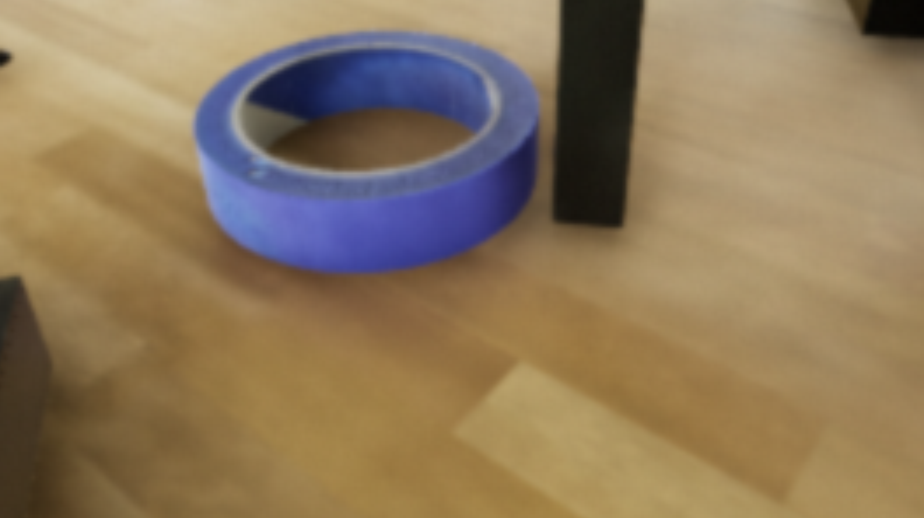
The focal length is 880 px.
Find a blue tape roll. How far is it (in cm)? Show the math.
Location: (449, 190)
Edge pixels: (200, 152), (538, 152)
Apparent size = 538 - 200 = 338 px
Physical size ≈ 9.5 cm
Depth = focal length × physical size / apparent size = 880 × 9.5 / 338 = 24.7 cm
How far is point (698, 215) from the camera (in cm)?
25.6
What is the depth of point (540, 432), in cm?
19.2
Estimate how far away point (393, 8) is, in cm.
39.2
